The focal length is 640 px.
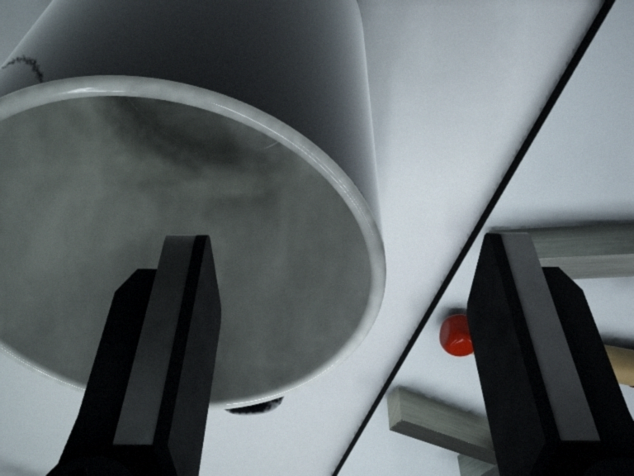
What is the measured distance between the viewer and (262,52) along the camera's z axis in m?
0.105

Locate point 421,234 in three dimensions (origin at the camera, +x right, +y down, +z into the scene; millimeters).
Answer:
(38, -1, 235)

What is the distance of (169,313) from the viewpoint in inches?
3.51

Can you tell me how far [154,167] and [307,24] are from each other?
8.7 cm

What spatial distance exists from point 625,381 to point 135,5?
0.236 meters

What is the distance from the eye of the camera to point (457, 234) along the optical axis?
0.771 feet

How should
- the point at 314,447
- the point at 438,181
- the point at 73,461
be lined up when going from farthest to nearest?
1. the point at 314,447
2. the point at 438,181
3. the point at 73,461

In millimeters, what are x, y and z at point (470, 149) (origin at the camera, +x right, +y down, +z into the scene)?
(50, -29, 210)

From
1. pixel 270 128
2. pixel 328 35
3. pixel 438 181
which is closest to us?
pixel 270 128

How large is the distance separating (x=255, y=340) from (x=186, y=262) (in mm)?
59

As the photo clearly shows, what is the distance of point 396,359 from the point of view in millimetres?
285

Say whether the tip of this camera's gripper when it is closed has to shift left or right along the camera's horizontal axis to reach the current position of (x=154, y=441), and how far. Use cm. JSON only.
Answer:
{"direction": "left", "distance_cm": 2.4}

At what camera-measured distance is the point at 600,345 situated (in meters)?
0.089

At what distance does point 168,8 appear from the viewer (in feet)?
0.348

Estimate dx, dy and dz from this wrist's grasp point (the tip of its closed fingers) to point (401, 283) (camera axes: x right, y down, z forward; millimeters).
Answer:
(28, 12, 143)

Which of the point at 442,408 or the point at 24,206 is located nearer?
the point at 24,206

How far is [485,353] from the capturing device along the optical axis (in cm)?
10.2

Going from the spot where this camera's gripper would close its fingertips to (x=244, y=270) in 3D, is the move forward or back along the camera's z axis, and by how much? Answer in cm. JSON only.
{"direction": "forward", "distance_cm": 6.0}

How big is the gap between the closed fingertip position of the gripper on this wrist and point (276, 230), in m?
0.070

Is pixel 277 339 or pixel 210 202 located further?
pixel 210 202

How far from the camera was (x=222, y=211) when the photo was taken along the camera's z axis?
0.189 m

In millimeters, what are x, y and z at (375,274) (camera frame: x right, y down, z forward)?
(10, 6, 113)

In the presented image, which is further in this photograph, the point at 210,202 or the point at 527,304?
the point at 210,202

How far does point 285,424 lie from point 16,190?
0.214 meters

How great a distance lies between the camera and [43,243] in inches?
5.78

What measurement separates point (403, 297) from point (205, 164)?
100mm

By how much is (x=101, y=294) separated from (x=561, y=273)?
105 mm
